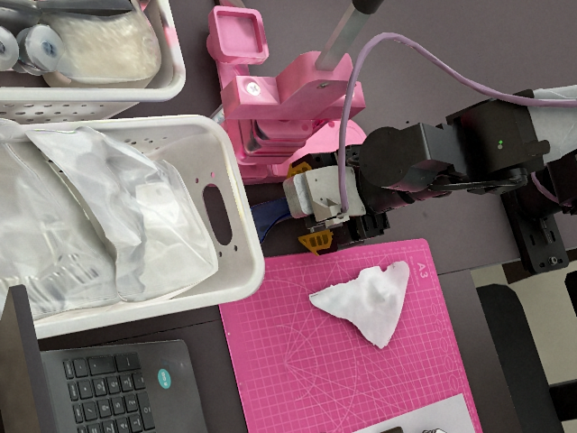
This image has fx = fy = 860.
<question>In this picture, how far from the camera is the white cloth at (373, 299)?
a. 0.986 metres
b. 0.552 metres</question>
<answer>a</answer>
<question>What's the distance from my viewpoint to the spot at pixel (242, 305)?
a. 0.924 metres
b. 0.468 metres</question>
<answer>a</answer>
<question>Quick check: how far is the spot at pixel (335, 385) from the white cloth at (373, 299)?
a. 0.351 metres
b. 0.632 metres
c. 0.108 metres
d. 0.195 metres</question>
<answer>c</answer>
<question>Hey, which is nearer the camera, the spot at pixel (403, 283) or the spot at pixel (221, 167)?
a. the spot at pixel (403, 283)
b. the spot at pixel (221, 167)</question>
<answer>b</answer>
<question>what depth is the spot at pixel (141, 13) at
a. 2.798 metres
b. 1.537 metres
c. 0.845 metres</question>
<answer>c</answer>
